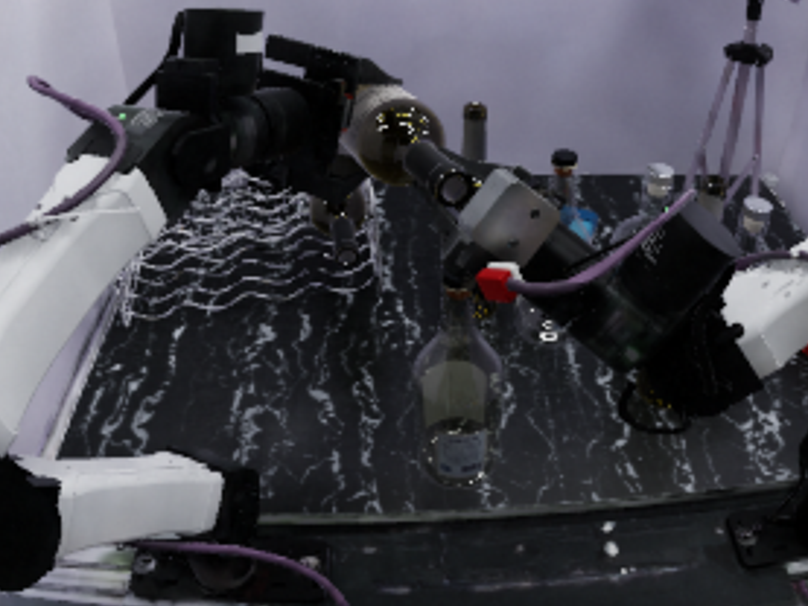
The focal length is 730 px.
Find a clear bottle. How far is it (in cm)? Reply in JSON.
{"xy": [462, 444], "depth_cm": 69.8}
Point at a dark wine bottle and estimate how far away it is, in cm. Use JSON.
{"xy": [386, 147], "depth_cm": 55.9}
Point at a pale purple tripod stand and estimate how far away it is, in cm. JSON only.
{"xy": [765, 53], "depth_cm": 94.7}
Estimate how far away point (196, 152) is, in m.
0.43
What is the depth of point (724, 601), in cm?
63.5
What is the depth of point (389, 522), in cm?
73.9
